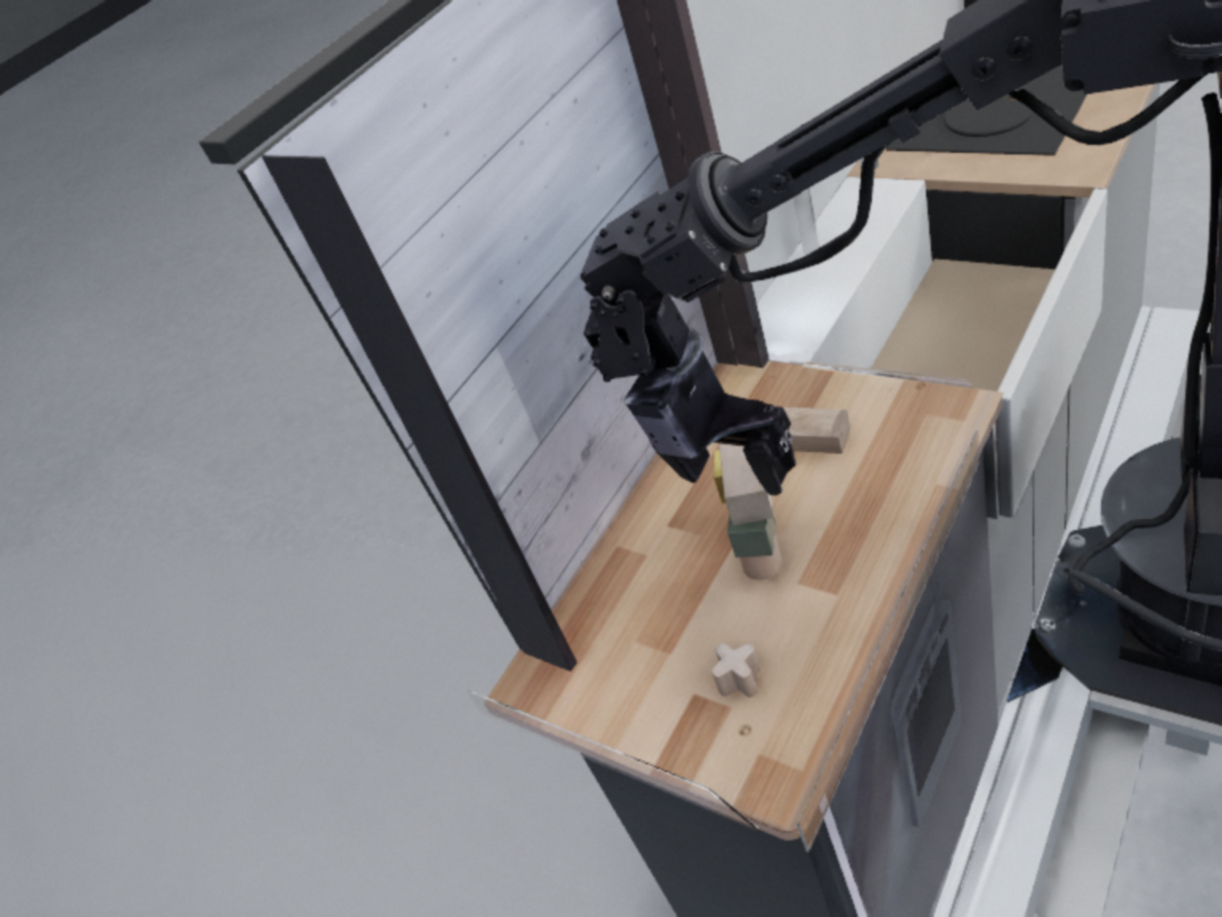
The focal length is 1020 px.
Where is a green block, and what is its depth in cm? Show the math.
Position in the image: (753, 546)
Endpoints: (728, 535), (774, 535)
Size in the image = 774 − 728 = 46 px
Actual size ≈ 3.3 cm
Depth = focal length × actual size / size in the image = 1020 × 3.3 / 46 = 73.2 cm
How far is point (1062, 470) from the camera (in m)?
1.165
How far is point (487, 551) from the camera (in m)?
0.649
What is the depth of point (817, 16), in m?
0.939
